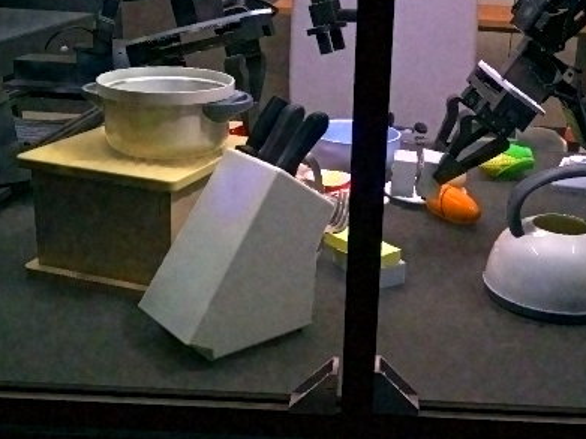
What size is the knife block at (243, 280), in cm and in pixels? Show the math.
Actual size ≈ 14.2 cm
Edges: (202, 354), (300, 181)
Size in the image = √((300 - 202)² + (354 - 181)²) = 199 px
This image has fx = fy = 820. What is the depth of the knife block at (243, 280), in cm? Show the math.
Depth = focal length · actual size / size in the image = 820 · 14.2 / 199 = 58.5 cm
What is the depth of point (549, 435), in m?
0.522
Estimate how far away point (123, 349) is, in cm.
60.2
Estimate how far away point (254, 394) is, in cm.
52.2
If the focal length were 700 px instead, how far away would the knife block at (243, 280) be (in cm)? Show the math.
Depth = focal length · actual size / size in the image = 700 · 14.2 / 199 = 49.9 cm
